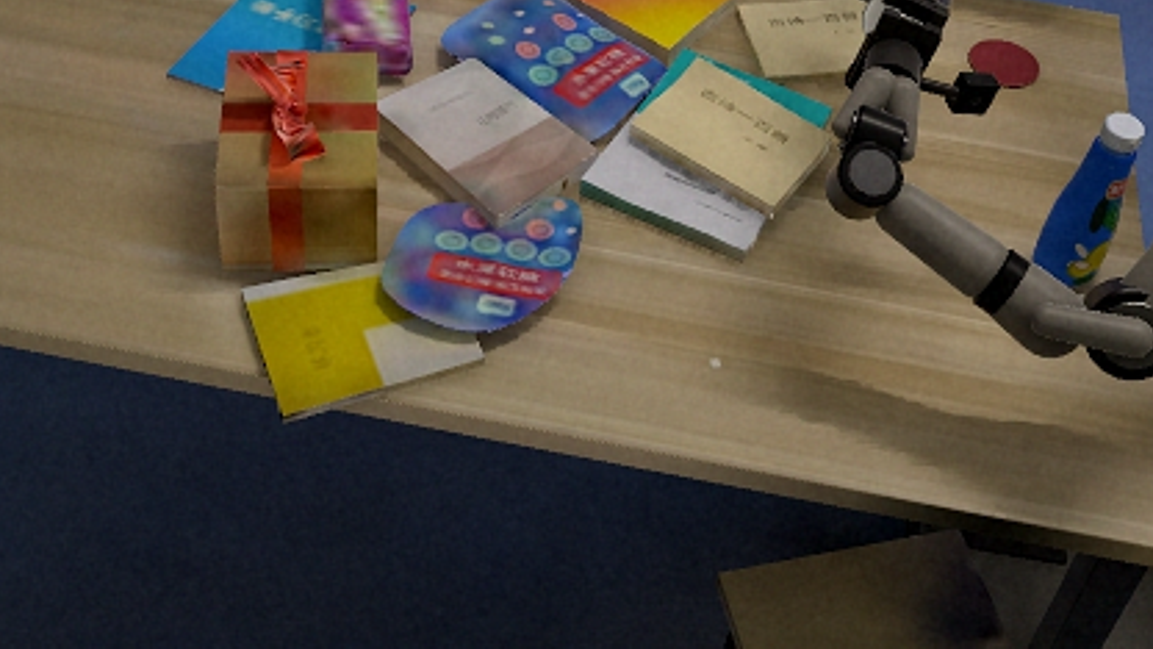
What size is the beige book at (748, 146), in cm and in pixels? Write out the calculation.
Actual size ≈ 19.7 cm
Edge pixels: (661, 94), (805, 180)
Size in pixels = √((805 - 661)² + (180 - 94)²) = 168 px
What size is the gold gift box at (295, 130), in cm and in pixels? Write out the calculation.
Actual size ≈ 23.9 cm
Edge pixels: (295, 49), (295, 271)
Size in pixels = 271 - 49 = 222 px
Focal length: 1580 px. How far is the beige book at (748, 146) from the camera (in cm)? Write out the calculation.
Distance = focal length · actual size / size in pixels = 1580 · 19.7 / 168 = 185.3 cm
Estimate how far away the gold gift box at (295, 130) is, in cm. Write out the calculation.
Distance = focal length · actual size / size in pixels = 1580 · 23.9 / 222 = 170.1 cm
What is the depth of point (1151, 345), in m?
1.438
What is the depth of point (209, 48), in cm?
183.9
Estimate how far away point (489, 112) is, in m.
1.793
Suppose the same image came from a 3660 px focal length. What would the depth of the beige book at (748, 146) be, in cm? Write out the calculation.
Distance = focal length · actual size / size in pixels = 3660 · 19.7 / 168 = 429.2 cm
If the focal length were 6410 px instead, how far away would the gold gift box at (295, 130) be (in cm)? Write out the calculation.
Distance = focal length · actual size / size in pixels = 6410 · 23.9 / 222 = 690.1 cm
